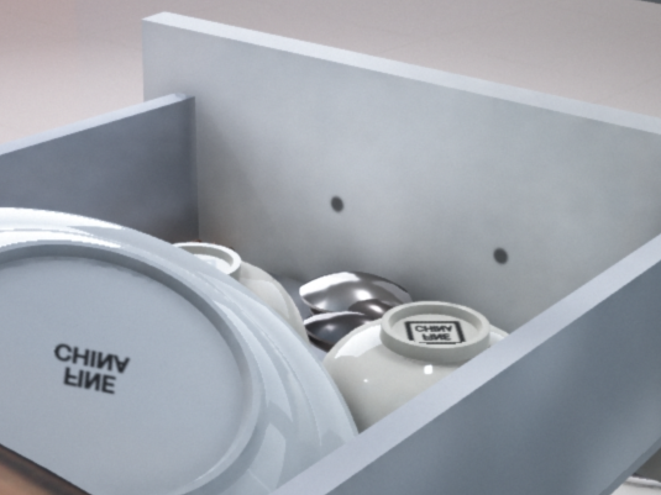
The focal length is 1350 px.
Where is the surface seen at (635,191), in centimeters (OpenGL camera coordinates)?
(13.5, 2.5, -59.4)

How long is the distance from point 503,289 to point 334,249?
0.104 m

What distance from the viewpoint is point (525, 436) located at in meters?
0.469

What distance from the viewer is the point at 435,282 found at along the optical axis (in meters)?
0.678

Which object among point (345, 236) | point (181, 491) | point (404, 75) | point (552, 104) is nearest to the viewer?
point (181, 491)

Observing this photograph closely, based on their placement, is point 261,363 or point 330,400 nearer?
point 261,363

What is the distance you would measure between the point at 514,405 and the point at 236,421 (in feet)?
0.310

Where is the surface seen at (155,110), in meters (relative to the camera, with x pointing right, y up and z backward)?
(-0.093, 0.073, -0.719)

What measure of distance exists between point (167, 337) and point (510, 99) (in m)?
0.227

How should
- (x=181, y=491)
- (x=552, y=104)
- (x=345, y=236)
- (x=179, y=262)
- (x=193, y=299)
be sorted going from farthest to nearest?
(x=345, y=236) > (x=552, y=104) > (x=179, y=262) > (x=193, y=299) > (x=181, y=491)

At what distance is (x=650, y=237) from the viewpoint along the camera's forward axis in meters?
0.596

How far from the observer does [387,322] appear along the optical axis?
0.554 metres

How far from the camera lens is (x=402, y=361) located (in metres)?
0.537

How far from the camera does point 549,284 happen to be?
636 millimetres

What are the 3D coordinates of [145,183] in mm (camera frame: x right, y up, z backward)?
(-100, 35, -728)

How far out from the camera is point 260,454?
45.4 centimetres

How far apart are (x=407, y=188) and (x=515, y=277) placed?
7.2cm

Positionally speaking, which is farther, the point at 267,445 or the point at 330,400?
the point at 330,400

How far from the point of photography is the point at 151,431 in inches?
17.39

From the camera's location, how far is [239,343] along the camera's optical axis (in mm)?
480

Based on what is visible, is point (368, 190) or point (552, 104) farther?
point (368, 190)

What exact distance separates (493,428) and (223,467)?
90 mm
